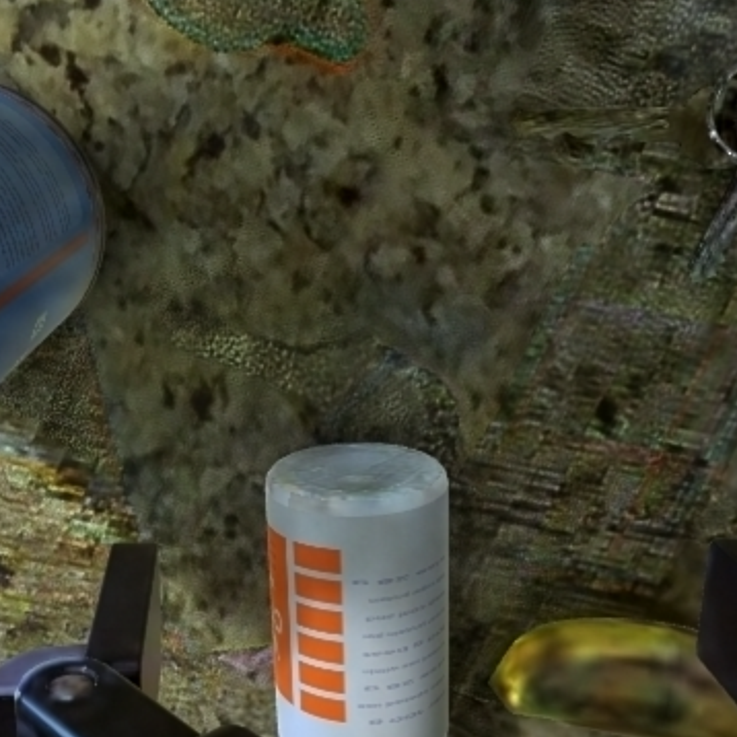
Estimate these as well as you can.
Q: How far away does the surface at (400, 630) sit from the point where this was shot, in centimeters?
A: Roughly 26.1 cm from the viewpoint.
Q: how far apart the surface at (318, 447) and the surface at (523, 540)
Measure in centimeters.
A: Around 6.9 cm, point to point.
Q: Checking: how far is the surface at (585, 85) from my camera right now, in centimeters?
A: Depth: 26.7 cm.
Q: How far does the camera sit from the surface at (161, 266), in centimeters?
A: Depth: 28.1 cm.
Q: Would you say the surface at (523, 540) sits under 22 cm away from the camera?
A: No.
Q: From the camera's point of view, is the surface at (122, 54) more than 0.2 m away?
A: Yes.
